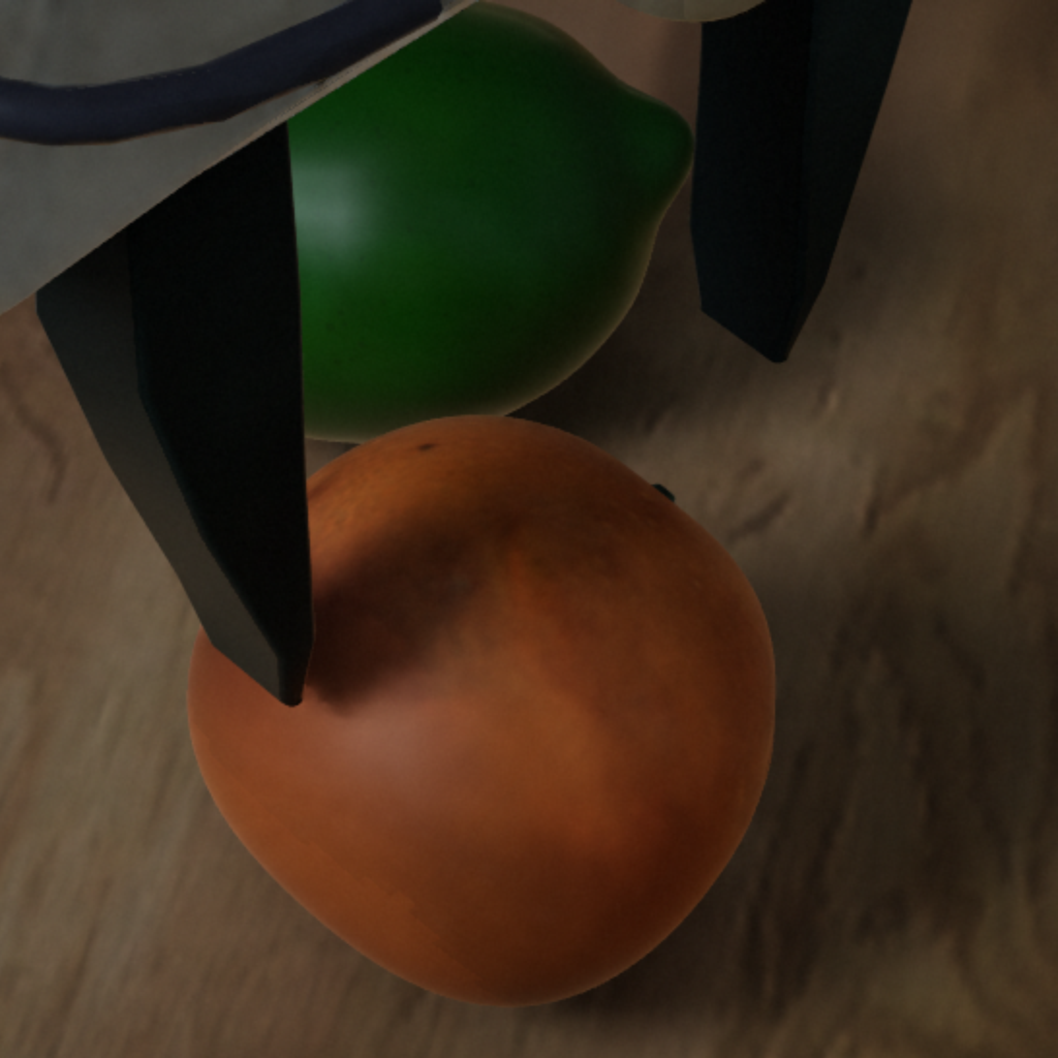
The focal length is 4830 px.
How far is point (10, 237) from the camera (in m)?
0.490
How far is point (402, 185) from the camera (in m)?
0.685
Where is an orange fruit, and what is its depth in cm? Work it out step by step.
Position in the image: (464, 704)
Opposite edges: (329, 927), (654, 484)
Size in pixels = sqrt((654 - 329)^2 + (927 - 484)^2) = 549 px
Actual size: about 7.1 cm
Distance = focal length * actual size / size in pixels = 4830 * 7.1 / 549 = 62.5 cm
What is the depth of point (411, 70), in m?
0.692
